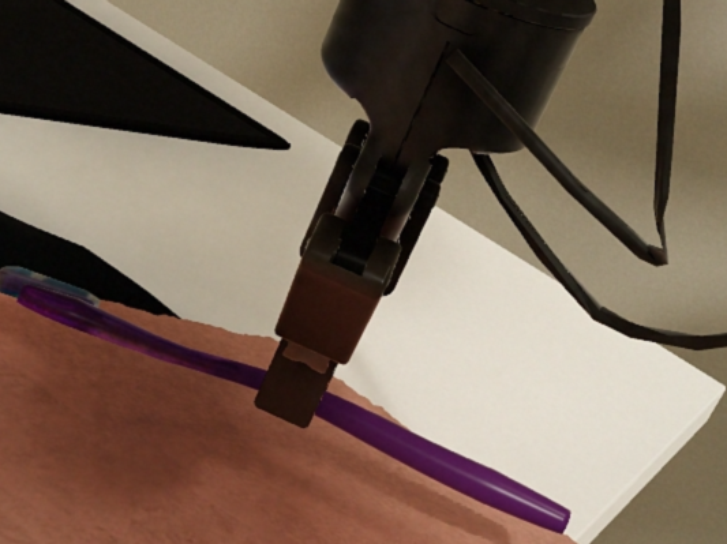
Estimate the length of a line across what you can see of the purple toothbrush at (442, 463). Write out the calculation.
Real size ≈ 1.2 cm
Opposite edges: (435, 481), (449, 450)
Apparent size = √((449 − 435)² + (481 − 450)²) = 34 px
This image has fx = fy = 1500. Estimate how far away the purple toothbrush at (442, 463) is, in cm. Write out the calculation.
Distance from the camera = focal length × real size ÷ apparent size = 1500 × 1.2 ÷ 34 = 52.9 cm
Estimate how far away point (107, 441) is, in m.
0.537
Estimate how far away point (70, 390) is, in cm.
55.5
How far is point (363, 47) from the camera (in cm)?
45.8
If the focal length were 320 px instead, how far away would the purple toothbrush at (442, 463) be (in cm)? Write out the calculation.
Distance from the camera = focal length × real size ÷ apparent size = 320 × 1.2 ÷ 34 = 11.3 cm
